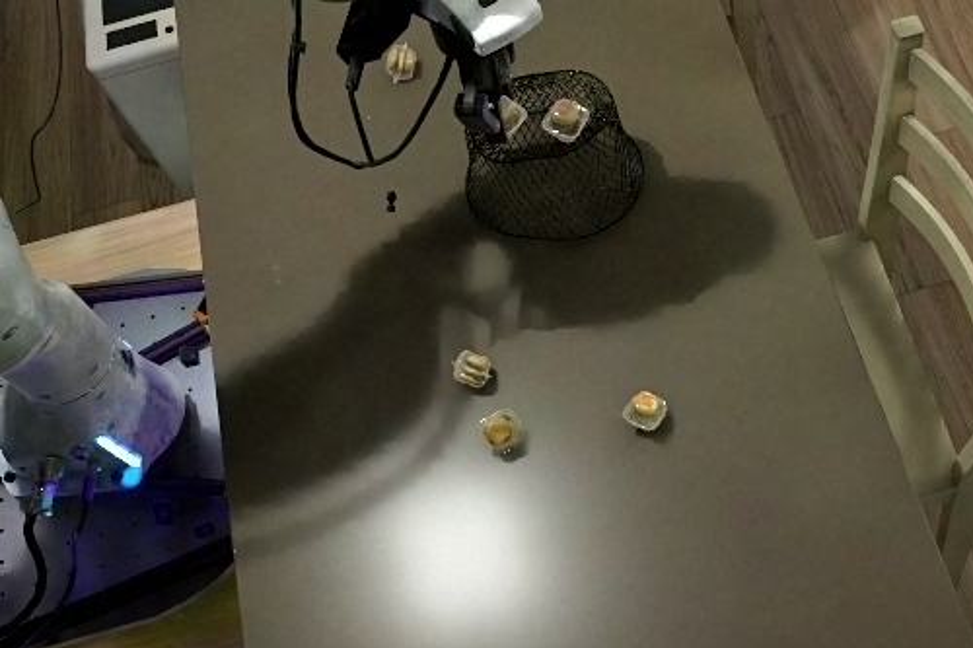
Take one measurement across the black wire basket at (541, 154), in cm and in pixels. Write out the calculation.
Actual size ≈ 19.0 cm
Edge pixels: (469, 158), (640, 153)
Apparent size = √((640 - 469)² + (158 - 153)²) = 171 px
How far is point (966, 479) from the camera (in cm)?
143.4
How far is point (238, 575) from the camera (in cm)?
120.3
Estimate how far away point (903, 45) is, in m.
1.352
